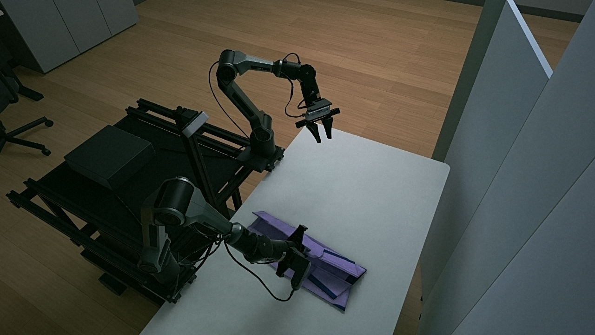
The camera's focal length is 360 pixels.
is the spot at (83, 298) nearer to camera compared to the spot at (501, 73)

no

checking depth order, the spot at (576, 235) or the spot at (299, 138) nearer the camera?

spot at (576, 235)

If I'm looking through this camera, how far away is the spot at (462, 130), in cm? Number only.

147.2

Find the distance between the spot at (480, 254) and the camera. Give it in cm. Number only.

99.1

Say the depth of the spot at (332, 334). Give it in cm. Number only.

103.1

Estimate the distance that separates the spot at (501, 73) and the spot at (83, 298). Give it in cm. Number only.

216.4

